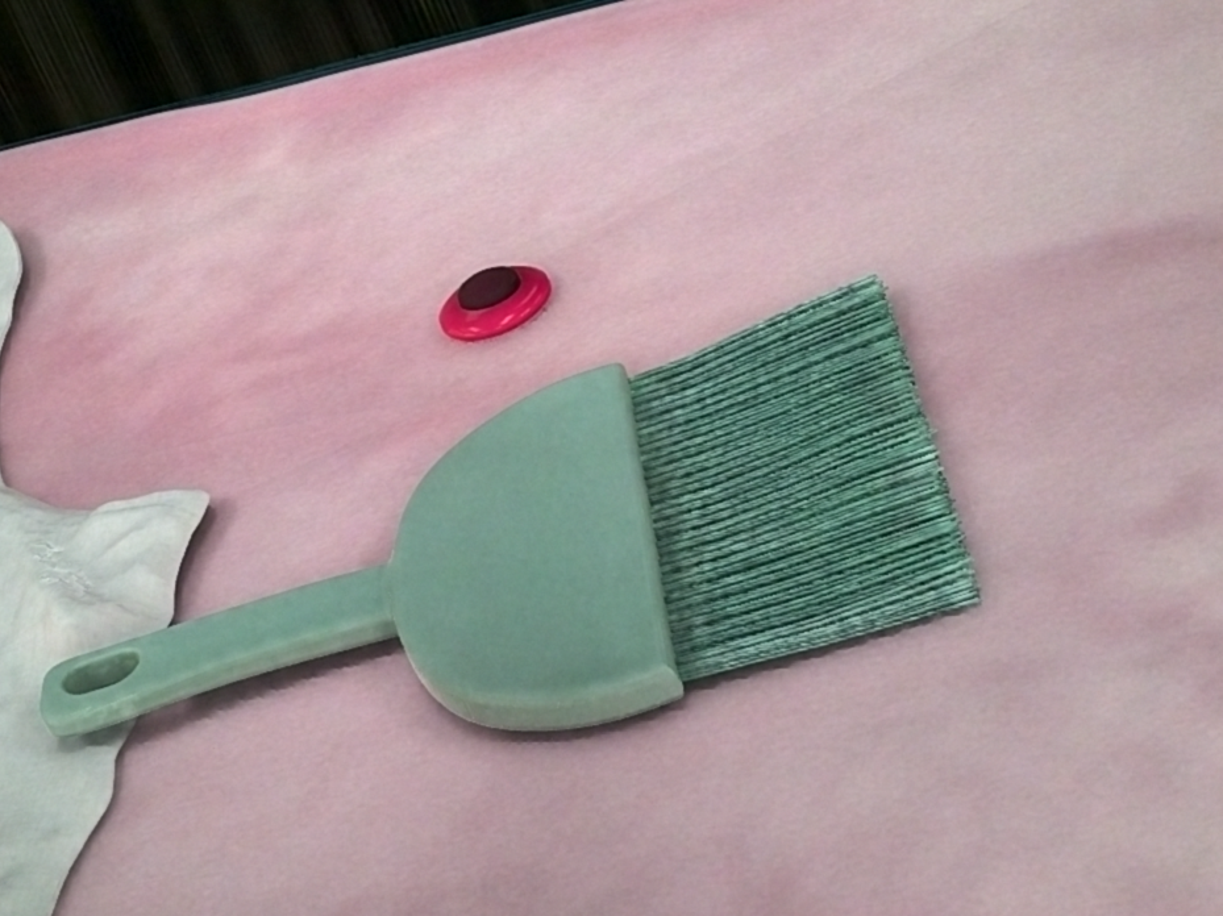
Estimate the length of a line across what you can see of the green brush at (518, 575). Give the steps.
Real size ≈ 18.9 cm
Opposite edges: (51, 734), (930, 436)
Size in pixels = √((930 − 51)² + (734 − 436)²) = 928 px
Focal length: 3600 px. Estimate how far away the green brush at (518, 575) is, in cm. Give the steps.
Depth = focal length × real size / size in pixels = 3600 × 18.9 / 928 = 73.3 cm
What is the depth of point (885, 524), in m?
0.694
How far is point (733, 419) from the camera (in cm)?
74.7
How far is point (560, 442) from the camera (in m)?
0.754
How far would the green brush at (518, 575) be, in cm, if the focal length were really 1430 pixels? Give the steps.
Depth = focal length × real size / size in pixels = 1430 × 18.9 / 928 = 29.1 cm
